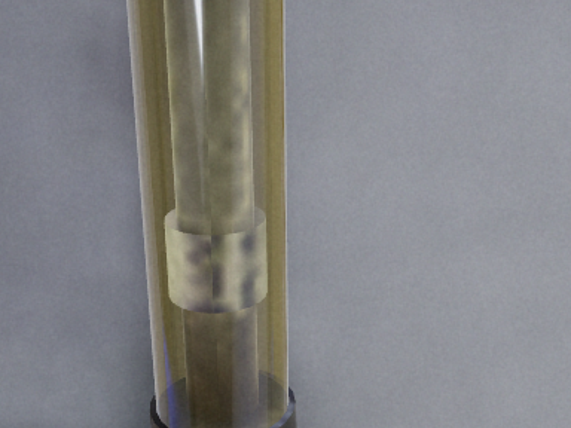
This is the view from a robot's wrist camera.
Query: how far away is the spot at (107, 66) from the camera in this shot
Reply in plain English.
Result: About 6.8cm.
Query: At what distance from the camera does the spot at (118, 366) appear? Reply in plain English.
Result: Roughly 7.7cm.
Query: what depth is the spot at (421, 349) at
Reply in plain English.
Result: 9.5cm from the camera.
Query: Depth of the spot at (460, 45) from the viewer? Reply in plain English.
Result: 8.3cm.
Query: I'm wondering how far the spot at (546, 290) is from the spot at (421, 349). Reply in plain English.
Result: Close to 1.9cm.
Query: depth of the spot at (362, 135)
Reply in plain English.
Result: Somewhere near 8.1cm.
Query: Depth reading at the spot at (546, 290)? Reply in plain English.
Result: Its depth is about 10.1cm.
